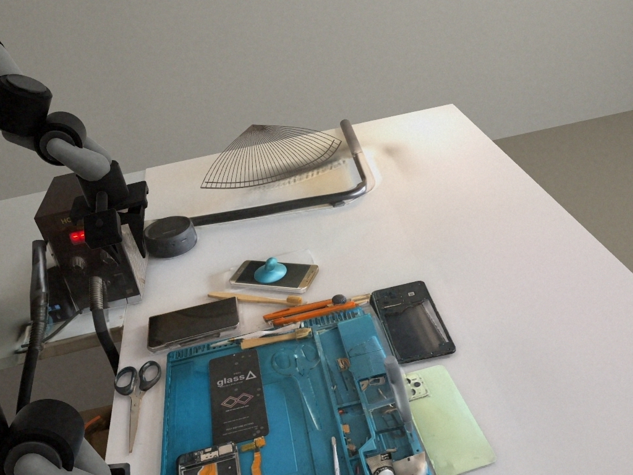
| camera depth of point x=259, y=425 | 0.79 m. |
| direct distance the orange utility knife located at x=324, y=307–point x=250, y=376 | 0.16 m. |
| the orange utility knife located at x=324, y=307 vs the black replacement screen located at x=230, y=408 closest | The black replacement screen. |
| the light green phone back cover located at x=440, y=408 distance to camera | 0.77 m. |
| the round black speaker located at x=171, y=233 vs the black phone located at x=225, y=324 nearer camera | The black phone. |
| camera-to-point x=133, y=274 distance | 1.04 m. |
